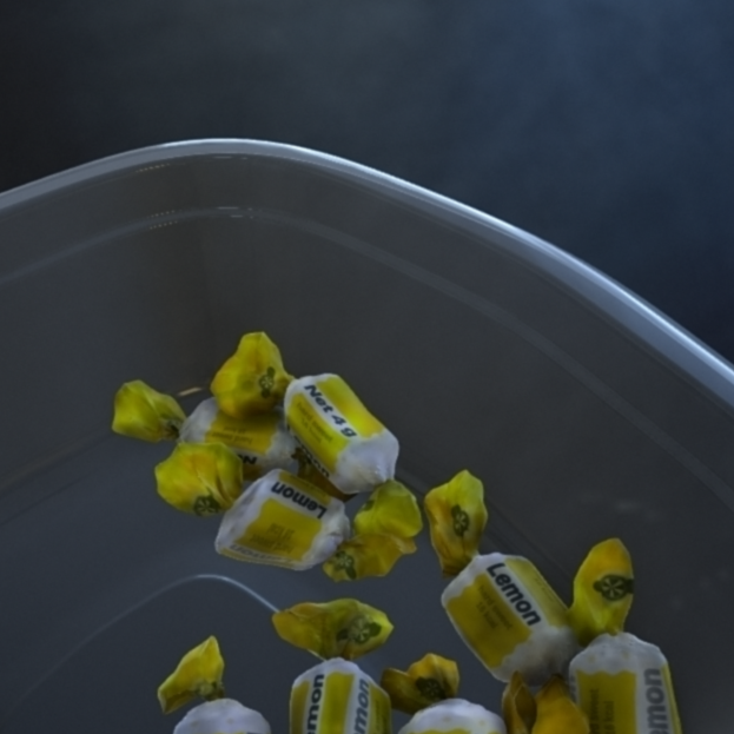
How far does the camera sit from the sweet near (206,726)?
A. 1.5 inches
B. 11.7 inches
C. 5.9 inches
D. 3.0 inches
C
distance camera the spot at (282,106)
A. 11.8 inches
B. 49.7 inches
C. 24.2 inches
A
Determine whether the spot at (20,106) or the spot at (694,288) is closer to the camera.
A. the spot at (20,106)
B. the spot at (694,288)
B
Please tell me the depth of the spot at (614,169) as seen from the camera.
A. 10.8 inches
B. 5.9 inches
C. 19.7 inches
A
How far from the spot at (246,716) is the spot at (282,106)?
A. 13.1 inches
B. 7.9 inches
B
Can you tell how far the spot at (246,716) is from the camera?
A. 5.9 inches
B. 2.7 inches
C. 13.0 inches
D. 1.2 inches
A
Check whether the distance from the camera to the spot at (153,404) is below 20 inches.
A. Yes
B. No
A
